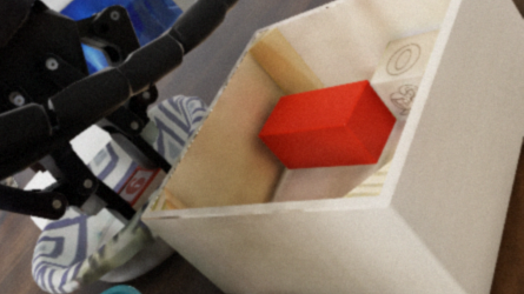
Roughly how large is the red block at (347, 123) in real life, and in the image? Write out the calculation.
Actual size ≈ 6.8 cm
Opposite edges: (261, 129), (396, 120)
Size in pixels = √((396 - 261)² + (129 - 120)²) = 135 px
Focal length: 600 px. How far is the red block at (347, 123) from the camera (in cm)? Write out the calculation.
Depth = focal length · actual size / size in pixels = 600 · 6.8 / 135 = 30.2 cm
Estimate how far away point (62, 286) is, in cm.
32.6
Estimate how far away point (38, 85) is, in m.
0.31
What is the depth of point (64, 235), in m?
0.40
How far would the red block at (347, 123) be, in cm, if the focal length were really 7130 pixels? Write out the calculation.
Depth = focal length · actual size / size in pixels = 7130 · 6.8 / 135 = 359.1 cm
